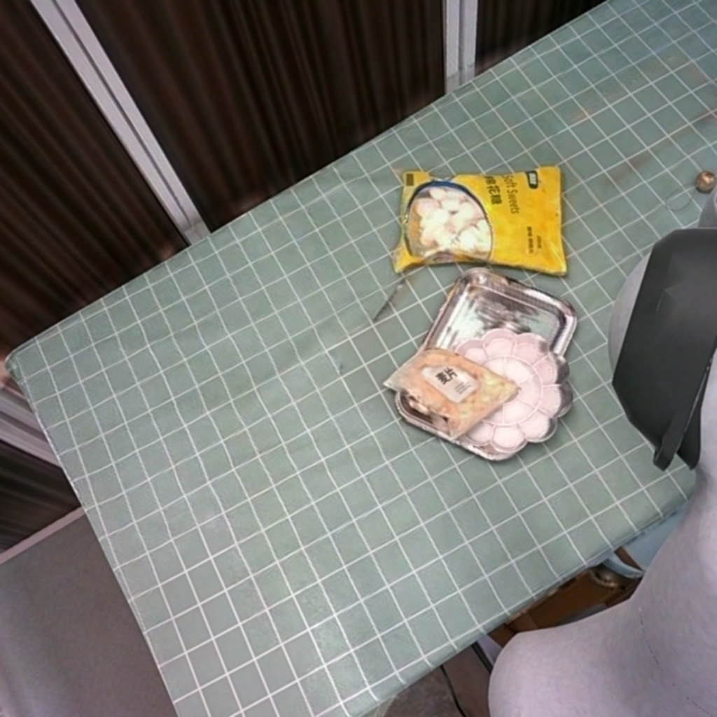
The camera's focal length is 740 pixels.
hey which is further back, the pink flower-shaped plate located at 501,358 or pixel 294,135
Answer:
pixel 294,135
Checking: how far is the pink flower-shaped plate located at 501,358 from pixel 582,108?
Answer:
around 44.4cm
Is pixel 475,207 farther from the camera than pixel 78,291? Yes or no?
Answer:
no
What's the camera depth reading for pixel 596,630?
Answer:
around 49.9cm
Camera-wise, pixel 582,108 or pixel 255,508, which is closer?
Answer:
pixel 255,508
i need the depth for pixel 629,178
Answer:
around 110.1cm
